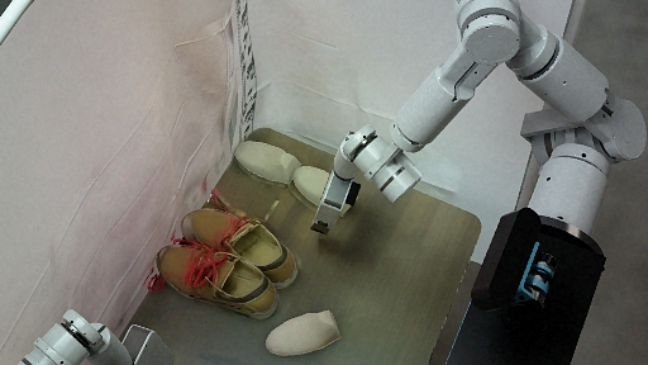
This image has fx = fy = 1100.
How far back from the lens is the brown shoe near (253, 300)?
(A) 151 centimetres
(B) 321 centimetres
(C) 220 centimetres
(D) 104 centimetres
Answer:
C
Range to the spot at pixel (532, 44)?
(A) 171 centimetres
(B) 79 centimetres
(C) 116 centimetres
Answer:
A
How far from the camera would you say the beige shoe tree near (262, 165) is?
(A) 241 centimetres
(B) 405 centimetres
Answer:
A
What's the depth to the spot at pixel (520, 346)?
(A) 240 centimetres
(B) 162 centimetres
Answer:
B
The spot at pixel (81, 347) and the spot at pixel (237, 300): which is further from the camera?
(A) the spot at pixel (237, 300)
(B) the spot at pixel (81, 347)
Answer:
A
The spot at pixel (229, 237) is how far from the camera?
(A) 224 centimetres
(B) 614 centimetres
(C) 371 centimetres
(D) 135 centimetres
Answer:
A
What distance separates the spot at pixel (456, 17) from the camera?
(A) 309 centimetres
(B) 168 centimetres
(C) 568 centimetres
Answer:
B
